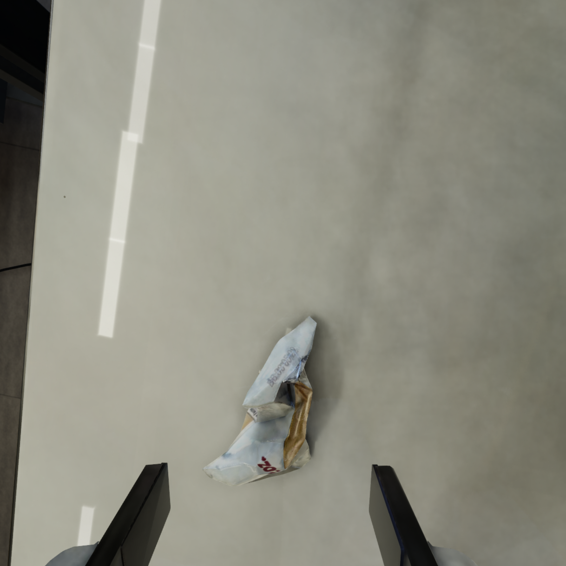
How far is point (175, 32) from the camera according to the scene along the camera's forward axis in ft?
0.51

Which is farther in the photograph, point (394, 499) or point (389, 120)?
point (389, 120)

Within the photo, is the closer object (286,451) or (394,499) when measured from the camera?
(394,499)

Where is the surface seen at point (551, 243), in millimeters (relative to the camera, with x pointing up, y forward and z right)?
(22, 165, 151)

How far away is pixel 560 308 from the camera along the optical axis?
0.17 meters

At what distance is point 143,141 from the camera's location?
16.2 cm

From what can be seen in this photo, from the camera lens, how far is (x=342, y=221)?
16.6cm

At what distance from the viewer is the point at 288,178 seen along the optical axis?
0.535 feet

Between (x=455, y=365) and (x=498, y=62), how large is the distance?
0.542 feet

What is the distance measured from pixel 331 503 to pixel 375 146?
225 mm

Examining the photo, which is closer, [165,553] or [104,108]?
[104,108]

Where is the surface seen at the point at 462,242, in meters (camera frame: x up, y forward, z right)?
(0.023, 0.166, 0.101)

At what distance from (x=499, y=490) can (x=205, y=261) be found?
0.24 metres

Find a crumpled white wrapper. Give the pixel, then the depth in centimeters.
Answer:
(262, 447), 14.6 centimeters

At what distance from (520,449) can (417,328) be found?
0.350 ft

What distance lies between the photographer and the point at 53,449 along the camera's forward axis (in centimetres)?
19.2

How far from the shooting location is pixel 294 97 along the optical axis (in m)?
0.16

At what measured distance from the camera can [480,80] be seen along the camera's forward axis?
154 mm
